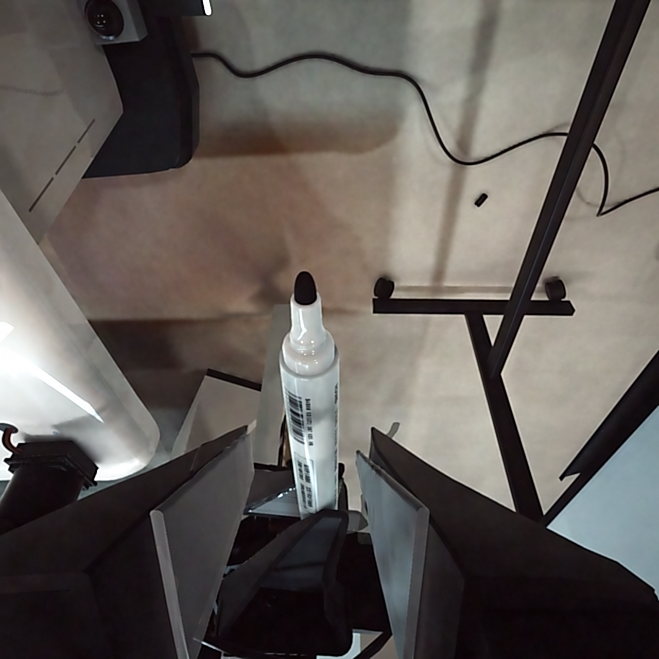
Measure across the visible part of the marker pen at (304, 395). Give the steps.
Actual span ~ 1.5 cm
Edge pixels: (283, 396), (339, 394)
Span in the image = sqrt((339 - 283)**2 + (396 - 394)**2) = 56 px
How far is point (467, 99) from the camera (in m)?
0.880
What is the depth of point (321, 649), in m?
0.191
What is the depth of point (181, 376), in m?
1.510
